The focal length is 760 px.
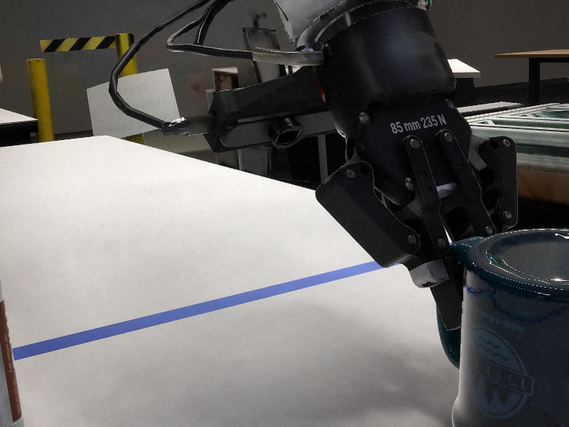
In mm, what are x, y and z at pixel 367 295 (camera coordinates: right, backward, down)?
(66, -598, 65)

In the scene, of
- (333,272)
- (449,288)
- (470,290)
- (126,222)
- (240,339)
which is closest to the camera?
(470,290)

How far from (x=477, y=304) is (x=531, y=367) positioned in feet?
0.121

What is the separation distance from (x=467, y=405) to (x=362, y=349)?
13.8cm

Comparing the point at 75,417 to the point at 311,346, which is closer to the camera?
the point at 75,417

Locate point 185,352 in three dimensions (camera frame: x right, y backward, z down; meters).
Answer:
(-0.066, -0.512, 0.093)

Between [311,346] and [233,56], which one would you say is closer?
[233,56]

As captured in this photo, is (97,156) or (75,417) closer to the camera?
(75,417)

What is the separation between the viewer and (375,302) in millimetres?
580

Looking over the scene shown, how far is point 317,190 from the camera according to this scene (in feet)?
1.344

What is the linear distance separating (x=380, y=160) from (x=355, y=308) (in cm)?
18.9

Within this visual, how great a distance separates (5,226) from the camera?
92.1 centimetres

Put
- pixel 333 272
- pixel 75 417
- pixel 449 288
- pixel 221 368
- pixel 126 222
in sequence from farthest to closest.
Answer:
pixel 126 222 > pixel 333 272 > pixel 221 368 > pixel 75 417 > pixel 449 288

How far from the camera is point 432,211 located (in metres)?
0.408

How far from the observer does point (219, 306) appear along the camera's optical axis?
23.44 inches

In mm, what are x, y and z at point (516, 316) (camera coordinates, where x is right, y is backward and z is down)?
(101, -324, 45)

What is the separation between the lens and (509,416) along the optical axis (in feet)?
1.105

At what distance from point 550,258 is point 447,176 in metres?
0.087

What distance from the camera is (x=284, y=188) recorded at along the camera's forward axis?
40.99 inches

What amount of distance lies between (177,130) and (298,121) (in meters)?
0.080

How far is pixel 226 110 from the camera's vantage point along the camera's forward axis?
46.8 centimetres

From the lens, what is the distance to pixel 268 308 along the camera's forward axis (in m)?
0.583

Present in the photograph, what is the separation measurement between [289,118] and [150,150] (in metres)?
1.042
